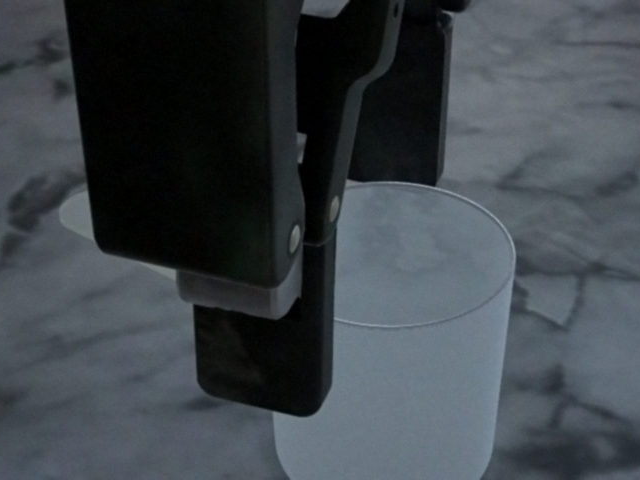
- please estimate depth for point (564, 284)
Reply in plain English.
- About 14.5 inches.
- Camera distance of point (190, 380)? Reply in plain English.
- Estimated at 13.4 inches.
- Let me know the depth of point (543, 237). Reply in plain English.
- I'd say 15.2 inches.
